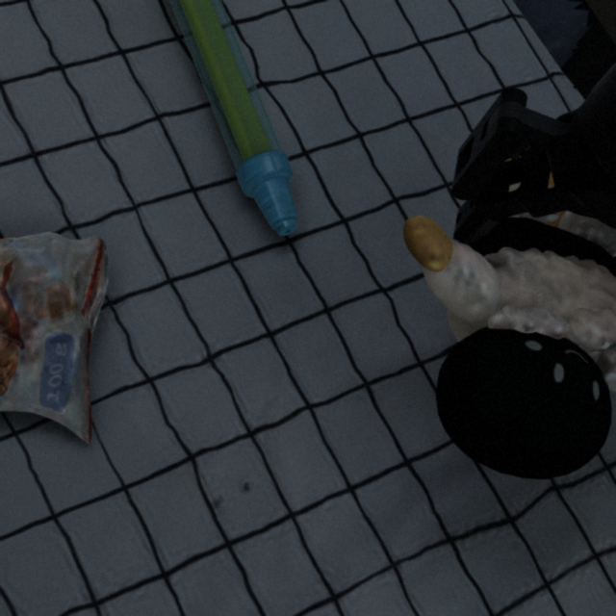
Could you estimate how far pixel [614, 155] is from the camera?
~579mm

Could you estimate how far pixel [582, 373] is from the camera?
~639mm

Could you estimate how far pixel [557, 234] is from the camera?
~679mm

